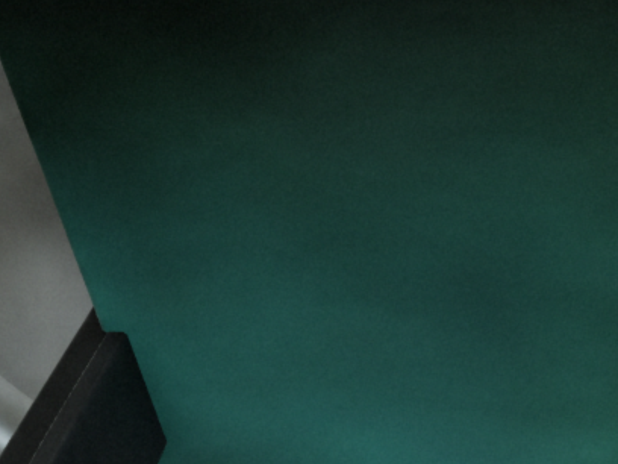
Going by depth from the camera, is point column 161, row 310 the nearer one relative to point column 323, row 78?
Answer:
No
Is it point column 106, row 393 or point column 343, row 106 that's closer to the camera?
Answer:
Point column 343, row 106
What's the range from the camera to point column 449, row 158?
Answer:
66 mm
How much distance separates the camera from point column 121, row 203?
Answer:
76 mm
Camera-to-point column 190, row 150 range?
Answer:
71 mm
What is the Euclidean distance between point column 343, row 106 and point column 190, row 150?
Answer:
15 mm
